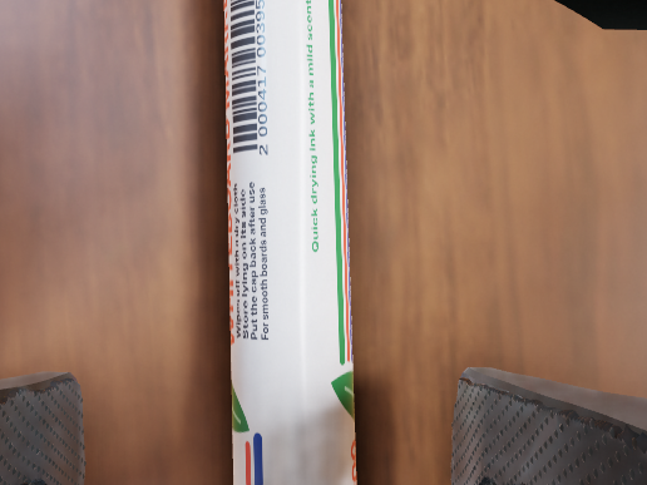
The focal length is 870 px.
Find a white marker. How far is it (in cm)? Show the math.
Location: (309, 391)
Opposite edges: (228, 227), (348, 225)
Size in the image = √((348 − 228)² + (227 − 225)²) = 120 px
True size ≈ 1.5 cm
Depth = focal length × true size / size in the image = 870 × 1.5 / 120 = 10.9 cm
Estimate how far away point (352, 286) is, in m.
0.121
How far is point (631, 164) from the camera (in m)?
0.117
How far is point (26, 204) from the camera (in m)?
0.129
